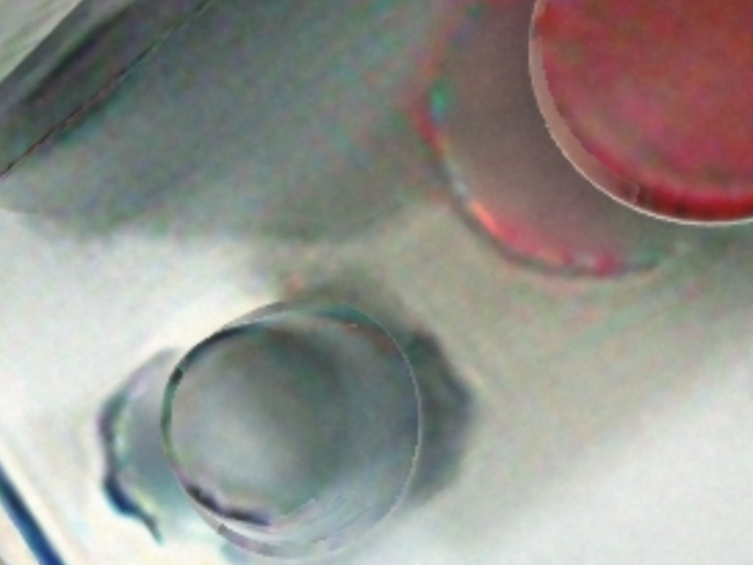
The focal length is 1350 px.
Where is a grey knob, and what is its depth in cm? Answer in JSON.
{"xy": [278, 441], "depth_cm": 14.7}
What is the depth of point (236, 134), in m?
0.174
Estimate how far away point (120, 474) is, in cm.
17.0
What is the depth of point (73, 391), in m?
0.174
